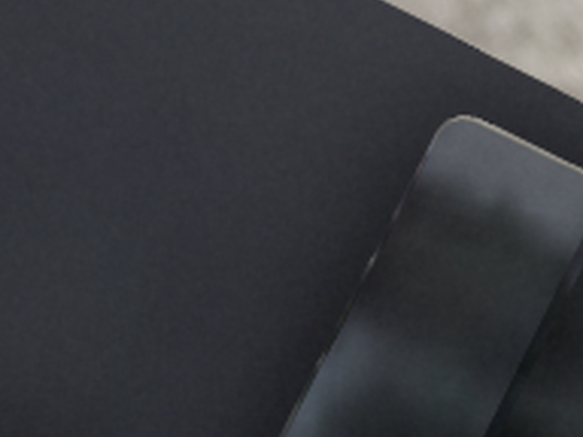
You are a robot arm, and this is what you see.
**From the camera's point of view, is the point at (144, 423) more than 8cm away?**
yes

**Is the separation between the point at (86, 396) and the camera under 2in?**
no

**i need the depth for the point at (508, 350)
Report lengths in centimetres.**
9.5cm

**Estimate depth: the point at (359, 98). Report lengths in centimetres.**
11.1cm

